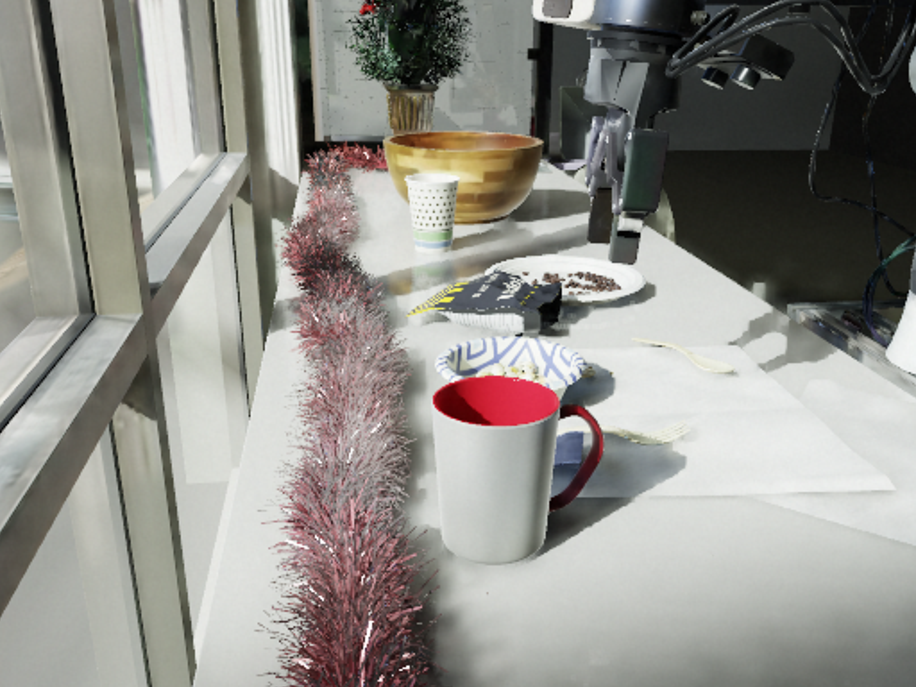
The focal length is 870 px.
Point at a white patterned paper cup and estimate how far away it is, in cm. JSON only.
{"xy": [433, 210], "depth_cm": 137.3}
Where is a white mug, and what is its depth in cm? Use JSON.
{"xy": [494, 491], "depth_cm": 56.4}
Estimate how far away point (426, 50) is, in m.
1.932
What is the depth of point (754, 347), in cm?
101.0
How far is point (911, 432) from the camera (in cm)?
79.7
